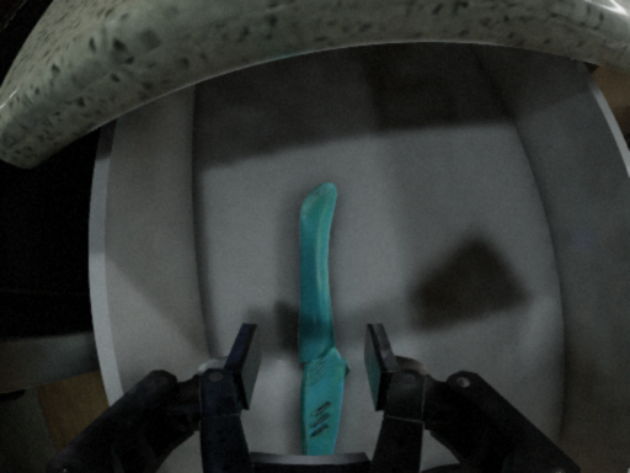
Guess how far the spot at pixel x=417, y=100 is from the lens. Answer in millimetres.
Around 178 mm.
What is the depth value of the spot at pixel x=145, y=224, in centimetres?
About 12.6 cm.
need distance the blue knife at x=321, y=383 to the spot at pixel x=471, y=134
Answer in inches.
Somewhere around 7.5 in.
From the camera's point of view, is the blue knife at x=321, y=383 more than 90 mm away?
yes
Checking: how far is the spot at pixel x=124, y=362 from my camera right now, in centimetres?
Around 9.0 cm.
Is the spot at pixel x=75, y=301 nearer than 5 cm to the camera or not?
no
